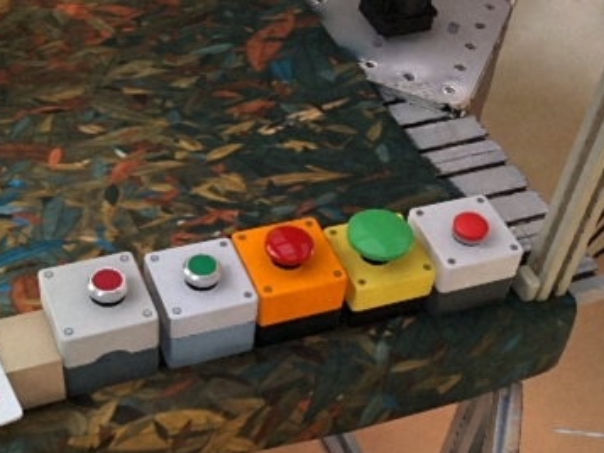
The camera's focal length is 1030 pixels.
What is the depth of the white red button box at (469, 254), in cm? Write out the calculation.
True size ≈ 9.4 cm
Edge pixels: (457, 199), (480, 305)
Size in the image = √((480 − 457)² + (305 − 199)²) = 108 px
Distance from the camera = focal length × true size ÷ size in the image = 1030 × 9.4 ÷ 108 = 89.6 cm
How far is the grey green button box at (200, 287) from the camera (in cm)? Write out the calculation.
True size ≈ 9.3 cm
Edge pixels: (191, 245), (217, 358)
Size in the image = √((217 − 191)² + (358 − 245)²) = 116 px
Distance from the camera = focal length × true size ÷ size in the image = 1030 × 9.3 ÷ 116 = 82.6 cm
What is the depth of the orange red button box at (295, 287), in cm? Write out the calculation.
True size ≈ 9.9 cm
Edge pixels: (281, 223), (306, 337)
Size in the image = √((306 − 281)² + (337 − 223)²) = 117 px
Distance from the camera = focal length × true size ÷ size in the image = 1030 × 9.9 ÷ 117 = 87.2 cm
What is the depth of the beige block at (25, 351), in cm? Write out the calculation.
True size ≈ 7.0 cm
Edge pixels: (14, 316), (43, 403)
Size in the image = √((43 − 14)² + (403 − 316)²) = 92 px
Distance from the camera = focal length × true size ÷ size in the image = 1030 × 7.0 ÷ 92 = 78.4 cm
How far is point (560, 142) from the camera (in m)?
1.75
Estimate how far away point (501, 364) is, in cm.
91.3
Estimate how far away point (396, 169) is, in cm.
100.7
